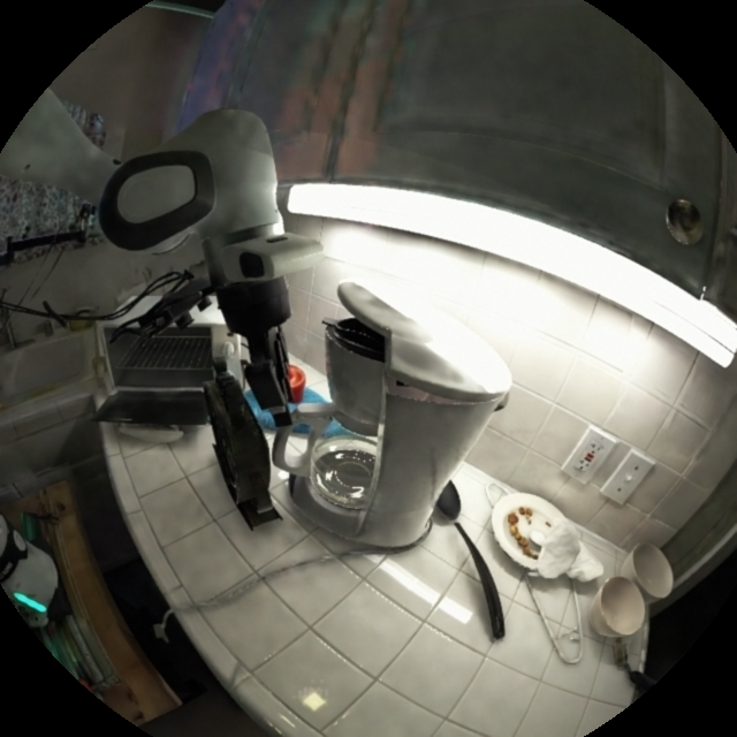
> how far away is the spot at pixel (495, 498) from the camera in this shot
21 inches
> Give the 3D distance separating the white plate at (511, 548) and the spot at pixel (351, 286).
19 inches
> What's the depth to the crumpled white napkin at (559, 562)?
14 inches
> How big is the depth gap between the white plate at (511, 548) and the white coffee maker at (437, 344)?
4 inches
> Between the black serving spoon at (473, 549) and the crumpled white napkin at (559, 562), what's the distance?
6 inches
